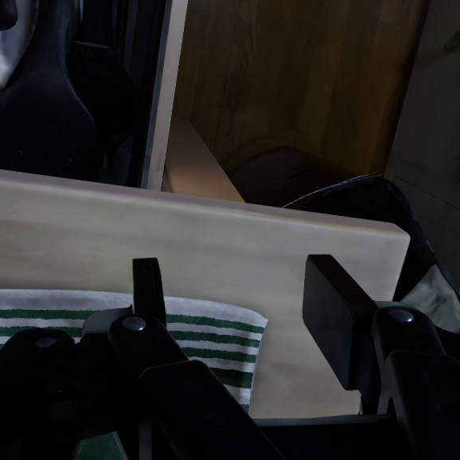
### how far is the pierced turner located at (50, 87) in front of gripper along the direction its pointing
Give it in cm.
around 28 centimeters

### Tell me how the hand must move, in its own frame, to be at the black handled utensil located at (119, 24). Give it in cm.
left 3 centimeters, up 7 centimeters, forward 33 centimeters

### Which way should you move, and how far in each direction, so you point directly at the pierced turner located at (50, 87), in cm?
left 8 centimeters, up 3 centimeters

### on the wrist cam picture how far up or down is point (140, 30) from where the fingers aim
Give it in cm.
up 7 centimeters

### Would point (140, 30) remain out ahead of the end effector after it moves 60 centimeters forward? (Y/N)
N

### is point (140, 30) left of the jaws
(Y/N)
Y

